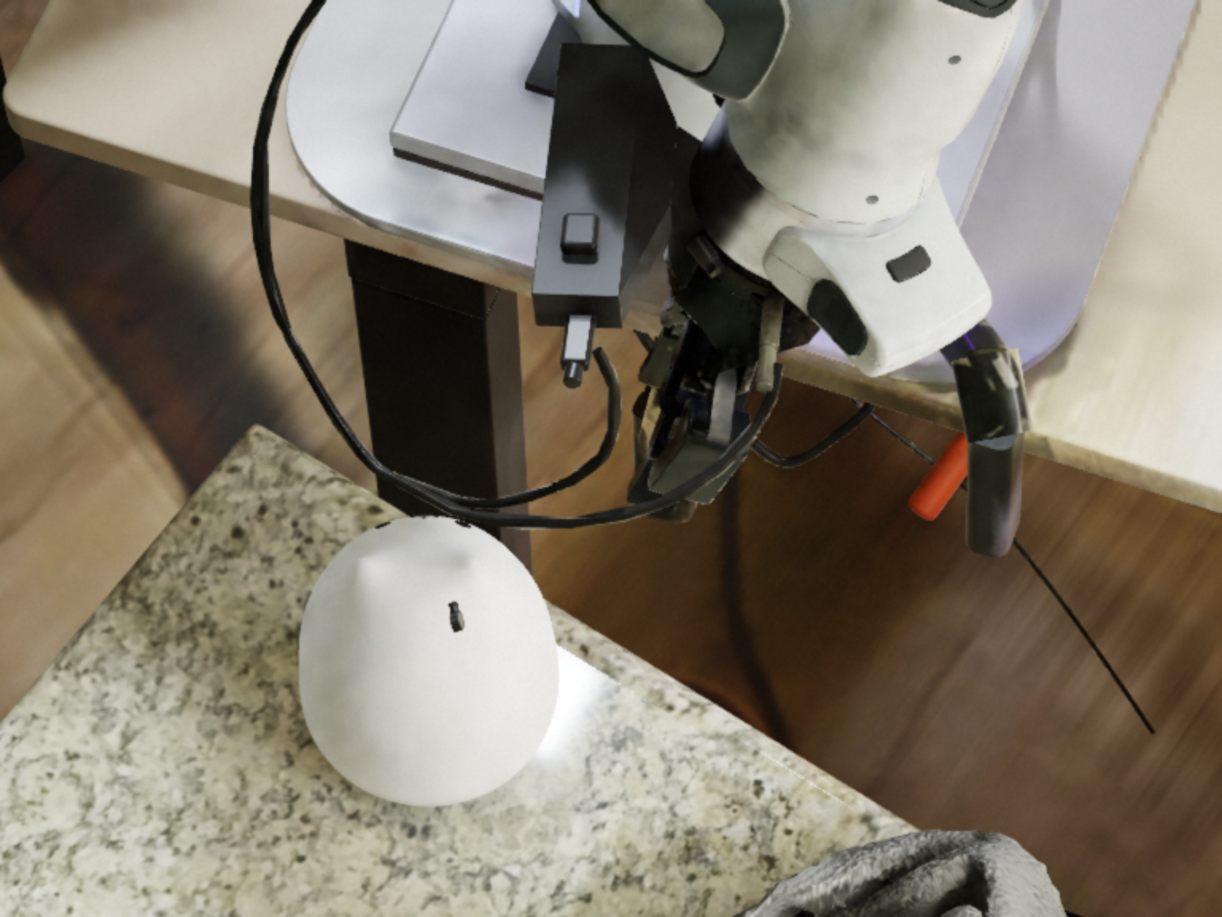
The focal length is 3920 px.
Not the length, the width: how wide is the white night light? Roughly 0.12 m.
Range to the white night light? Roughly 1.74 m.
